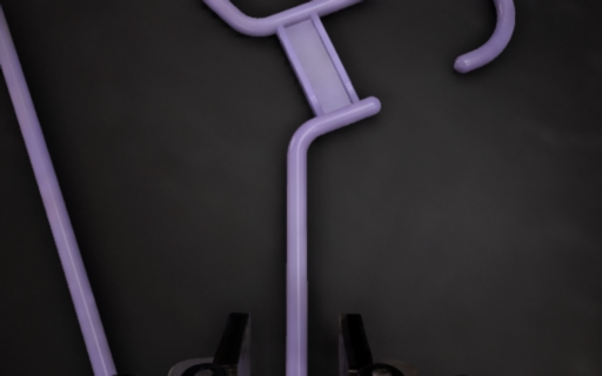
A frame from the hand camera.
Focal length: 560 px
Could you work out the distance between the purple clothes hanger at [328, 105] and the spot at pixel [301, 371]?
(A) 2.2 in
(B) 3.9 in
(B) 3.9 in
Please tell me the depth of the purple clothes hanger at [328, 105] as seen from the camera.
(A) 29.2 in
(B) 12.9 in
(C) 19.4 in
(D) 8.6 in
(D) 8.6 in
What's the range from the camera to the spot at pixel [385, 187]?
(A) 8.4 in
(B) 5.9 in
(A) 8.4 in
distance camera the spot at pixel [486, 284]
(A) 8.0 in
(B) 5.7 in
(A) 8.0 in
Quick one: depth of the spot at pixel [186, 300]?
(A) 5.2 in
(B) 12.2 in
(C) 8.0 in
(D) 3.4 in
(C) 8.0 in
